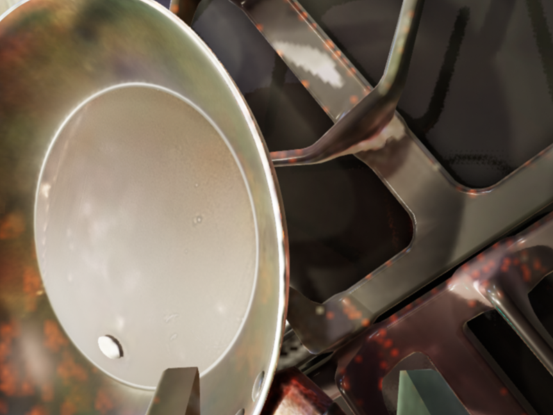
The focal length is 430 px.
Say the depth of the spot at (377, 291).
a. 13.5 inches
b. 7.2 inches

b. 7.2 inches

What is the distance between the camera and the grate at (447, 209)?
a. 6.6 inches
b. 16.0 inches
c. 4.2 inches
d. 10.3 inches

a. 6.6 inches

Distance of the spot at (111, 303) from the lens?
a. 8.2 inches
b. 13.7 inches

a. 8.2 inches

